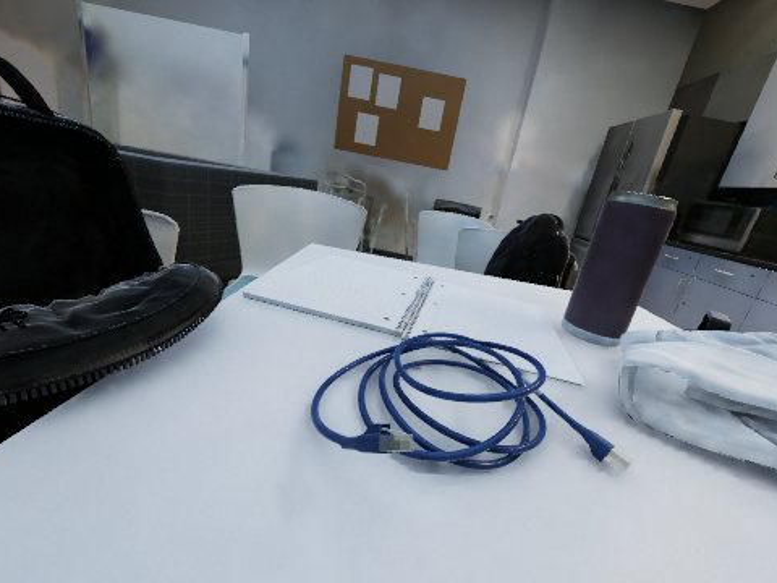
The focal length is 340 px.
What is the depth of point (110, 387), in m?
0.234
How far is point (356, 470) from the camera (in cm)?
20.7
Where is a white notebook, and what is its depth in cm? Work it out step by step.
Pixel: (331, 298)
Endpoints: (284, 273), (563, 346)
Size in the image = sqrt((563 - 284)^2 + (346 - 273)^2) = 288 px
True size: about 40.7 cm
Distance = focal length * true size / size in the image = 340 * 40.7 / 288 = 48.0 cm
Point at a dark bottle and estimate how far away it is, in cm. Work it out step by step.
Pixel: (599, 318)
Endpoints: (589, 343), (645, 194)
Size in the image = sqrt((645 - 589)^2 + (343 - 194)^2) = 159 px
True size: about 20.8 cm
Distance = focal length * true size / size in the image = 340 * 20.8 / 159 = 44.5 cm
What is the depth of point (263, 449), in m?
0.209
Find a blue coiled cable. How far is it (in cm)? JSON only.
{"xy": [382, 438], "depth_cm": 17.0}
